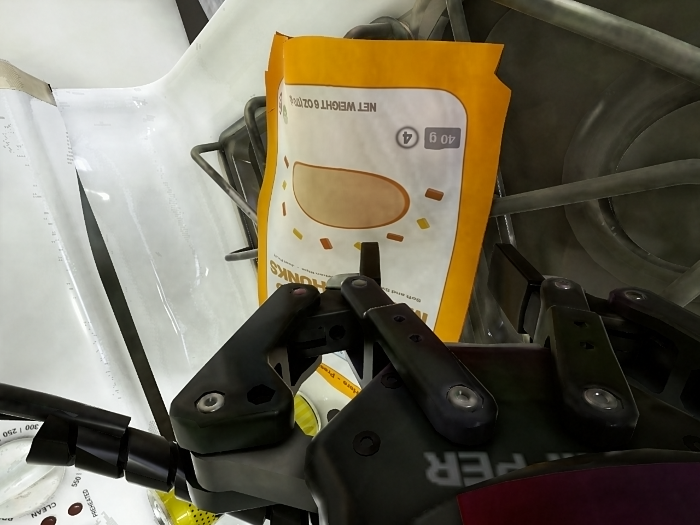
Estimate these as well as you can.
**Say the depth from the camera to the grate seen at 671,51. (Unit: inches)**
The camera is separated from the grate seen at 671,51 by 4.2 inches.

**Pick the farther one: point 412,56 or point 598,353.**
Between point 412,56 and point 598,353, the greater distance from the camera belongs to point 412,56.

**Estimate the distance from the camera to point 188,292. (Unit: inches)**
The image puts point 188,292 at a depth of 15.7 inches.

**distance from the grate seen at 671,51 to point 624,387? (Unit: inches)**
In the real scene, the grate seen at 671,51 and point 624,387 are separated by 3.8 inches, point to point.

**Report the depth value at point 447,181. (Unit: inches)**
Looking through the camera, point 447,181 is about 6.3 inches away.

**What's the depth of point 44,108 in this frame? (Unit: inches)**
The depth of point 44,108 is 12.3 inches.

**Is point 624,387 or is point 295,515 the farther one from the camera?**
Of point 624,387 and point 295,515, the one with the larger depth is point 295,515.

